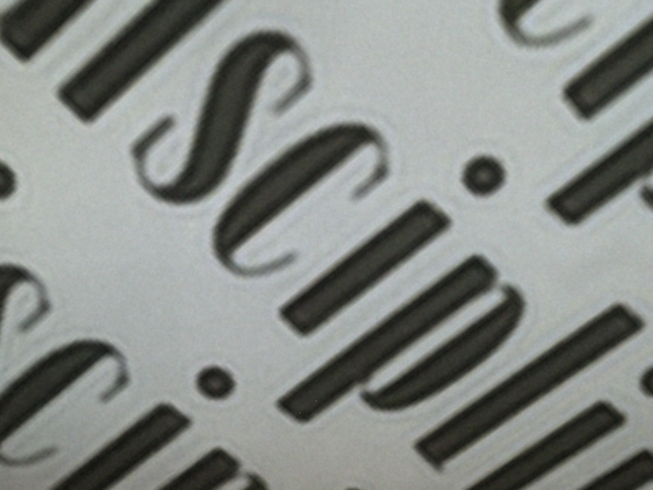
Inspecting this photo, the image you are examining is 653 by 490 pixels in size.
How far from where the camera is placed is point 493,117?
0.10 m

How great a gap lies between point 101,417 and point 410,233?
0.140 ft

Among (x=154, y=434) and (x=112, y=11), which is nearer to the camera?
(x=112, y=11)

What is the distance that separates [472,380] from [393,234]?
0.067 feet

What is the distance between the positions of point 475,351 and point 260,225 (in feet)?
0.09

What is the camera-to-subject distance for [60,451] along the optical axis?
11.4 centimetres

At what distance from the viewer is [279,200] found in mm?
100

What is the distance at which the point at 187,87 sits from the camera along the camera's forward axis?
3.76 inches

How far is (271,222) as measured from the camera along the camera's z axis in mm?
101

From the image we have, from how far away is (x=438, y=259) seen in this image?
102 millimetres

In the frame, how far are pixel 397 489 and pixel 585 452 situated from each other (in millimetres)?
23

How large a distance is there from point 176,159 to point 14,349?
30 millimetres

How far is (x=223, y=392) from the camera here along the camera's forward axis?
0.11 m

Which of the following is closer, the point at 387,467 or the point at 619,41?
the point at 619,41

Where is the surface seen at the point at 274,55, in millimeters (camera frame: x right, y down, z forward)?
(-5, -19, 94)

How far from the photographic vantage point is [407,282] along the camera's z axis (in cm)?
10.4

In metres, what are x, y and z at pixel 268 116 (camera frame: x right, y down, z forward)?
(-0.006, -0.013, 0.096)

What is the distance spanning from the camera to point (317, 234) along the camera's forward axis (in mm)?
102

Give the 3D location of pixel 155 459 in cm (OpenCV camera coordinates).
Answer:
(-2.0, 2.6, 11.4)

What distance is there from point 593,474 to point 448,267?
33 millimetres
